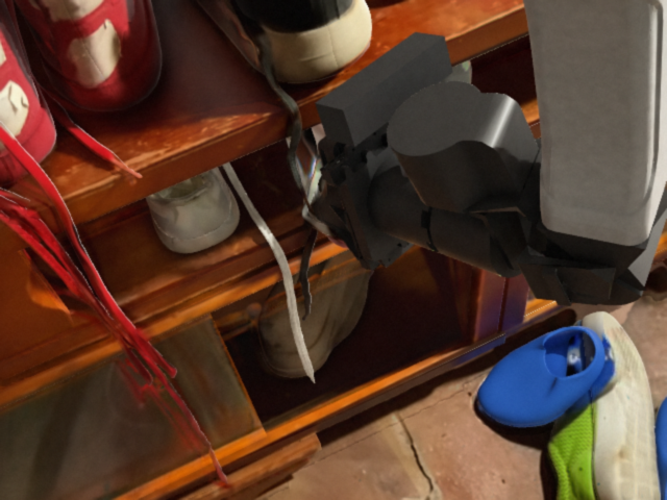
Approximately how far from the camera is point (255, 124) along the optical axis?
2.000ft

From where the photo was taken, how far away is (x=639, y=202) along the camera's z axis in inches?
17.29

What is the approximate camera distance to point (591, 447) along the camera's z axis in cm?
108.2

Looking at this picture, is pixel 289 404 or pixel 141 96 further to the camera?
pixel 289 404

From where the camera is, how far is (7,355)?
69.0cm

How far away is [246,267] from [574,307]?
0.648 meters

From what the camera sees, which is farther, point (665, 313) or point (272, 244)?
point (665, 313)

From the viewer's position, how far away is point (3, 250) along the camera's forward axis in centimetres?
59.7

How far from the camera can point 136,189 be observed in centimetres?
60.7

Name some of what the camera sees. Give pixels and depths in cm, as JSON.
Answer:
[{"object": "green white shoe", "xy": [618, 441], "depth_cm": 105.9}, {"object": "red white sneaker", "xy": [18, 134], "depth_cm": 56.3}, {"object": "blue slipper", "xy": [537, 367], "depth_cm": 112.8}]

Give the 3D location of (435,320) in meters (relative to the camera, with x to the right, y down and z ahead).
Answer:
(0.129, 0.089, 1.148)

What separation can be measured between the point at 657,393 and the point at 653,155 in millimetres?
813

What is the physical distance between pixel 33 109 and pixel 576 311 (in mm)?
861

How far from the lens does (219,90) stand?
624mm

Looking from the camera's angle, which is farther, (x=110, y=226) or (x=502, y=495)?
(x=502, y=495)

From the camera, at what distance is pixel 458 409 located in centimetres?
117.5

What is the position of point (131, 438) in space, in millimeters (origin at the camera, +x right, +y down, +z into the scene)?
(-200, 186, 895)

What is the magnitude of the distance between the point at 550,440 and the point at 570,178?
0.760 meters
